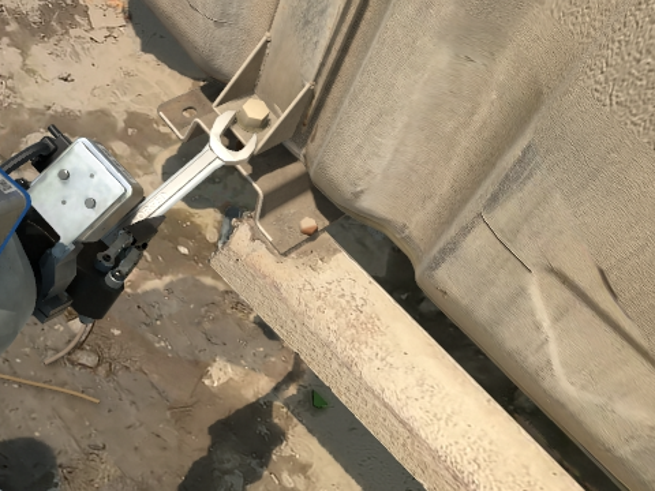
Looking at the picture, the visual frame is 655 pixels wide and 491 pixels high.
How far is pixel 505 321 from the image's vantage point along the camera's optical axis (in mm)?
580

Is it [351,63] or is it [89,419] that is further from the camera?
[89,419]

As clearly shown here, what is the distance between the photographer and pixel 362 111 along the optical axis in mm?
567

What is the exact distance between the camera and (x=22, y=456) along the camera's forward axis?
1098 mm

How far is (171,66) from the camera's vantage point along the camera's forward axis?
1.511 metres

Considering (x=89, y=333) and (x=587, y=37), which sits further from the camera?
(x=89, y=333)

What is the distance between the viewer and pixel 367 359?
0.652m

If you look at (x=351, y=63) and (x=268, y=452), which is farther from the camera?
(x=268, y=452)

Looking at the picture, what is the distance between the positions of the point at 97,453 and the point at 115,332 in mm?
179

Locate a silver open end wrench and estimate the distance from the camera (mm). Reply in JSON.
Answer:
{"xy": [169, 198], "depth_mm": 593}

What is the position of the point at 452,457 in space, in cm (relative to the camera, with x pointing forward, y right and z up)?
(63.0, 9.4, -16.0)

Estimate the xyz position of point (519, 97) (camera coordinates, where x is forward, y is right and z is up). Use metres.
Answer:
(0.507, 0.116, 0.090)

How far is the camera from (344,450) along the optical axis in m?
1.232

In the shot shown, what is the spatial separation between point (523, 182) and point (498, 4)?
0.104 m

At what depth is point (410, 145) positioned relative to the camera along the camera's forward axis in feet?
1.886

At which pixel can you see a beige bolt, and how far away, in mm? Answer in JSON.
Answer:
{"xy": [255, 113], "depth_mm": 627}

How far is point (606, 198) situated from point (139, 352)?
0.882 meters

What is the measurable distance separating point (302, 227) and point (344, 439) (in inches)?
25.11

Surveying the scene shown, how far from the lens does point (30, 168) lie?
1319mm
